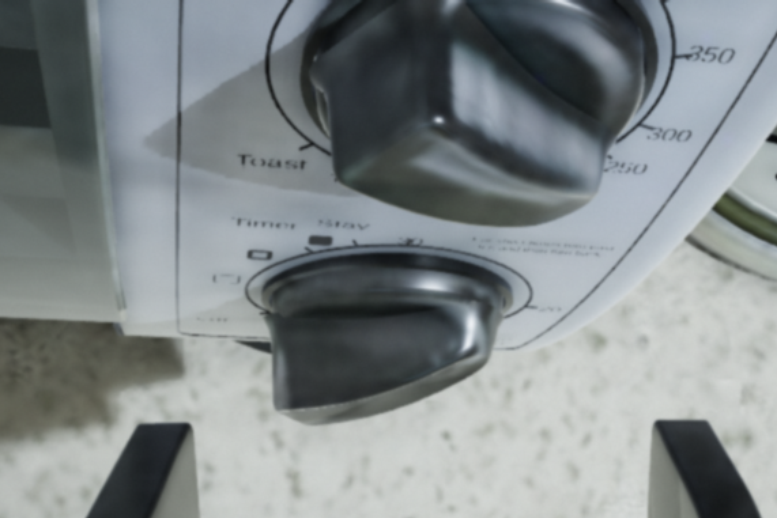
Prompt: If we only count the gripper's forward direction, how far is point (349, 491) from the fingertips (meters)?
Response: 0.079 meters.

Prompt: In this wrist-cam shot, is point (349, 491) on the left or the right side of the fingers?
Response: Left.

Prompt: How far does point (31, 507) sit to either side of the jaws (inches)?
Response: 3.1 inches to the left.

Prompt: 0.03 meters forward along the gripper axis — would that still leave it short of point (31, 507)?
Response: Yes.

